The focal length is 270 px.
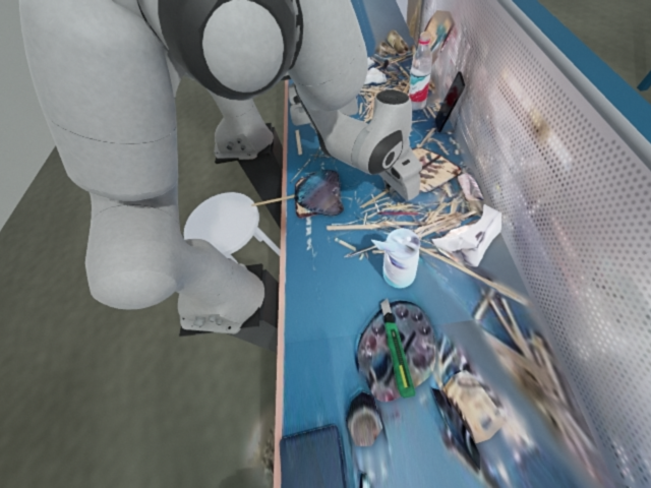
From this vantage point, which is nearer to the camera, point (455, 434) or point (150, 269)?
point (150, 269)

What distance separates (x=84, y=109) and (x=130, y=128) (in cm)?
3.3

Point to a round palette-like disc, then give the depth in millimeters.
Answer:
[421,348], 571 millimeters

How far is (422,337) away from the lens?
22.90 inches

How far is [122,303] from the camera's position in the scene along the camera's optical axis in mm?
369

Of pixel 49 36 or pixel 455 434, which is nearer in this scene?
pixel 49 36

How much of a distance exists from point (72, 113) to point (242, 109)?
695mm

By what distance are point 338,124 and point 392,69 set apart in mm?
700

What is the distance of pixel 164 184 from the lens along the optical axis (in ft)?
1.146

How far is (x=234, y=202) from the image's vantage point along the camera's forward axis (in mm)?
1314

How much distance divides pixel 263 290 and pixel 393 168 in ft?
1.487

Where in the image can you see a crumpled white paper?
(461, 243)

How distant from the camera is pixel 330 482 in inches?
19.53

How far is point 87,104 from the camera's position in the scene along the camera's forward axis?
0.817ft

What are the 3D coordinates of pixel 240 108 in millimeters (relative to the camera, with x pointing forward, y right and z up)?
(868, -262, 428)

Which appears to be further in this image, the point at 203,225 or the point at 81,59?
the point at 203,225

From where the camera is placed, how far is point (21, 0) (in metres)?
0.218

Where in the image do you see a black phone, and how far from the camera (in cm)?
[442, 113], 85.5 cm

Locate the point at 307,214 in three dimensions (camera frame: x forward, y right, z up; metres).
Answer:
(0.814, -0.049, 0.091)

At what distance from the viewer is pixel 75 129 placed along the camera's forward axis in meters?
0.265
